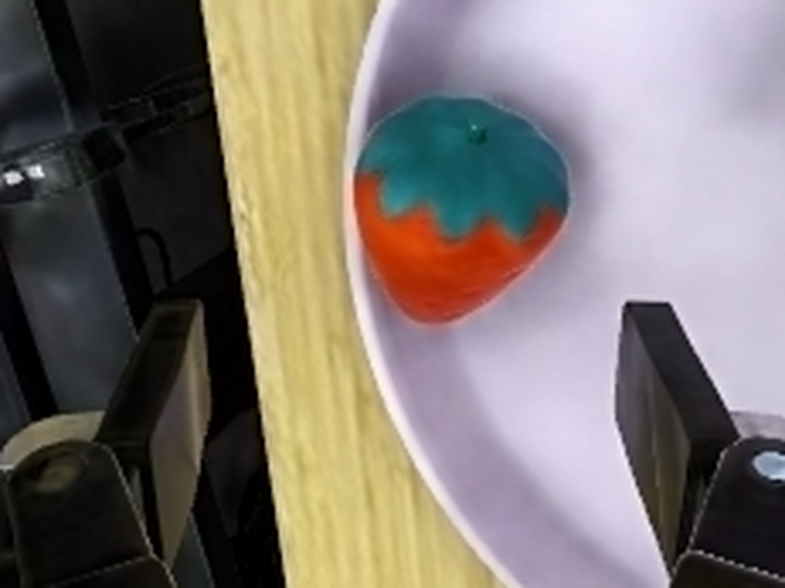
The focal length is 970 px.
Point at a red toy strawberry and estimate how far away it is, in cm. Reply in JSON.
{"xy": [429, 202], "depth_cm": 18.5}
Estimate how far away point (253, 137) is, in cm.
24.5
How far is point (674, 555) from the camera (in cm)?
12.1
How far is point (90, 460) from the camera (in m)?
0.106
